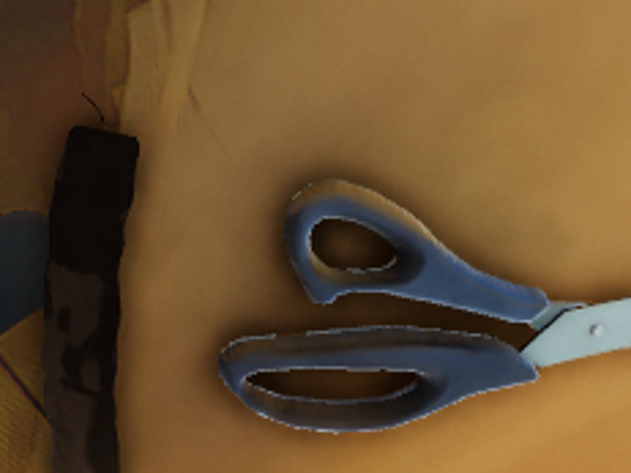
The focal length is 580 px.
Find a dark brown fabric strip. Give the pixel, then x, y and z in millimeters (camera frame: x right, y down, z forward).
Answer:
(91, 184), at (-67, -15, 161)

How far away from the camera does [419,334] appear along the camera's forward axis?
0.201m

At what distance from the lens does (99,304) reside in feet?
0.559

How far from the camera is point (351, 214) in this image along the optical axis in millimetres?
182

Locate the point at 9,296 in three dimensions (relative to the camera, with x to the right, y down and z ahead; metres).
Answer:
(-0.097, 0.020, 0.164)

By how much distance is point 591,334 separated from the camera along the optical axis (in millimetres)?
221

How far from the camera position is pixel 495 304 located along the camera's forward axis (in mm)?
203

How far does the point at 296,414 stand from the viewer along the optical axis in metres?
0.193

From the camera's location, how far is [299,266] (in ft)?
0.598

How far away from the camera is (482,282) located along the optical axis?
0.658ft

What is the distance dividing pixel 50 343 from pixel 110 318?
0.021 meters

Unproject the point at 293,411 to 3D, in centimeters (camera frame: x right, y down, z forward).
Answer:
(-1.1, 5.6, 19.3)
